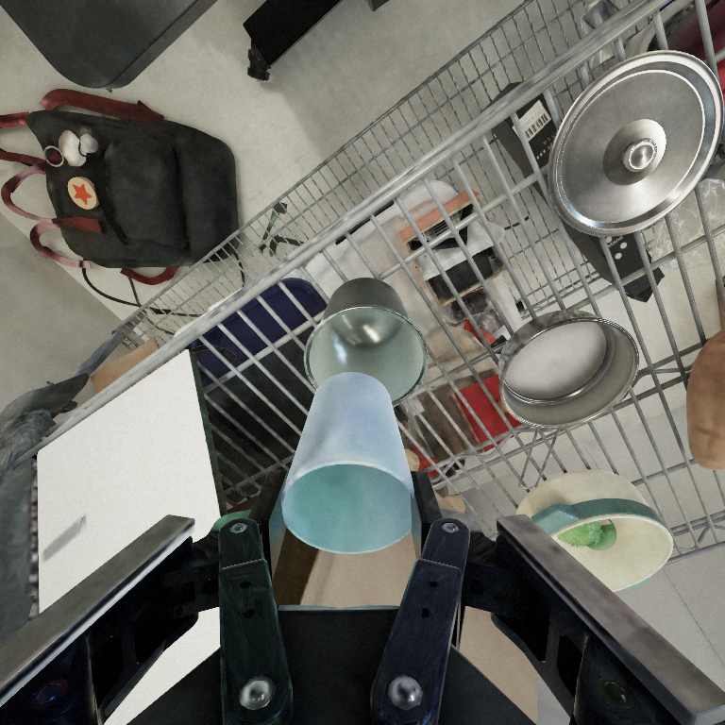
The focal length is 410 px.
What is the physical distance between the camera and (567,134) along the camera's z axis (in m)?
0.242

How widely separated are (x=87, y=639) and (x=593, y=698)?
0.331 feet

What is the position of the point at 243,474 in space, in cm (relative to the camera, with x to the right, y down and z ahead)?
(-11.7, 10.9, 40.2)

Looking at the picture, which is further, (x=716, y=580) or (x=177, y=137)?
(x=716, y=580)

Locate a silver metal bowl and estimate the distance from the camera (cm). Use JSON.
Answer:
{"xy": [572, 372], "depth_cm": 33.4}

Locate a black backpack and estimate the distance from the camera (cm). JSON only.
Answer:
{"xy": [103, 208], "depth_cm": 80.5}

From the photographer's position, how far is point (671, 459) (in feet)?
3.831

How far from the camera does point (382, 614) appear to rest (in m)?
0.096

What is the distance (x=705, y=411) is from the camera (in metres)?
0.310

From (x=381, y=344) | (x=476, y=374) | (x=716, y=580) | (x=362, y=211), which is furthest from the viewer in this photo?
(x=716, y=580)

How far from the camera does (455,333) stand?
72.3cm

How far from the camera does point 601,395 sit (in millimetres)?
327

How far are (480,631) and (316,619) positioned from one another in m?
0.403

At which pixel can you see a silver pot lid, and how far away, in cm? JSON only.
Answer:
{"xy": [632, 128], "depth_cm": 23.9}

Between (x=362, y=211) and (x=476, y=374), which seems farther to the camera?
(x=476, y=374)

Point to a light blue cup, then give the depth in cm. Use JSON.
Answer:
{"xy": [367, 472], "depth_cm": 19.9}

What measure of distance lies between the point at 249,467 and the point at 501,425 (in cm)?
62.5

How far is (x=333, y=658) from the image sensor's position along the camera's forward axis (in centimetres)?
8.4

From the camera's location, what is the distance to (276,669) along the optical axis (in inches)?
2.97

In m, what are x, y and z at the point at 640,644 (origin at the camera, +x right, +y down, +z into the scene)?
(0.054, 0.055, 0.081)

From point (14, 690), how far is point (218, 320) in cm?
25.2
